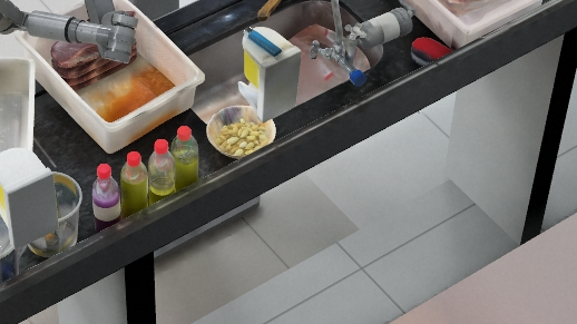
Operator: As seen in the photo, which lies farther from the camera: the raw steak near (62, 72) or pixel (258, 311)?
Robot: pixel (258, 311)
Operator: Check whether pixel (530, 48) lies at a greater depth than pixel (448, 199). True or false?
Robot: False
Operator: What's the depth to pixel (198, 204)? Measure in meters. Digits only.
Robot: 3.98
